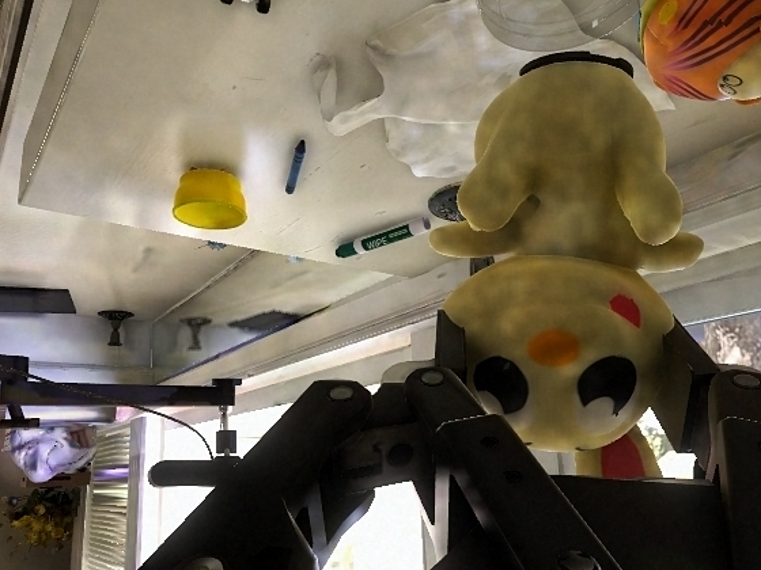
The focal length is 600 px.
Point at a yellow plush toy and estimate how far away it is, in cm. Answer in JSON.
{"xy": [549, 338], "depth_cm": 13.1}
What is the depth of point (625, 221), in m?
0.149
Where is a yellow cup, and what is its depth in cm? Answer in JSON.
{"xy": [212, 205], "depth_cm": 51.8}
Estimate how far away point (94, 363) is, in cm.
169.6
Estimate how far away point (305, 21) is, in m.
0.330
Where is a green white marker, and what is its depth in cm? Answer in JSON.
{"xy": [412, 227], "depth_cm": 60.2}
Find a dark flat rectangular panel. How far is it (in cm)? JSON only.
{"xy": [44, 301], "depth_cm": 151.0}
